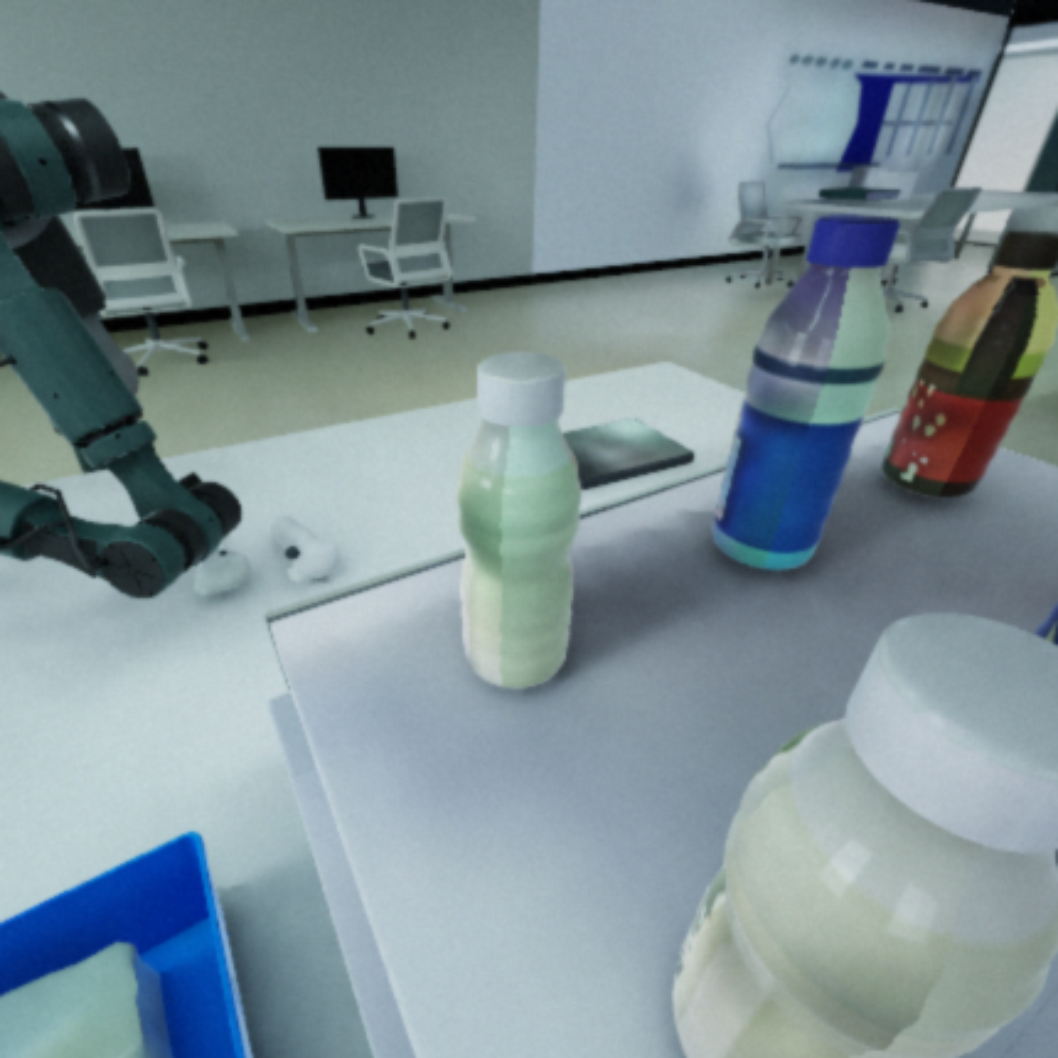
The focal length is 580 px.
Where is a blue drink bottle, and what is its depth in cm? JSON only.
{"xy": [800, 394], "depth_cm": 34.1}
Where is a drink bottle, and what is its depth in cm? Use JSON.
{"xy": [963, 431], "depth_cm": 45.7}
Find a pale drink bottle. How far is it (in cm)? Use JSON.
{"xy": [827, 997], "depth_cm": 12.3}
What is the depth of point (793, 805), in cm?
12.8
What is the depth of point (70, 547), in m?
0.483
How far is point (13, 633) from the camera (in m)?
0.605
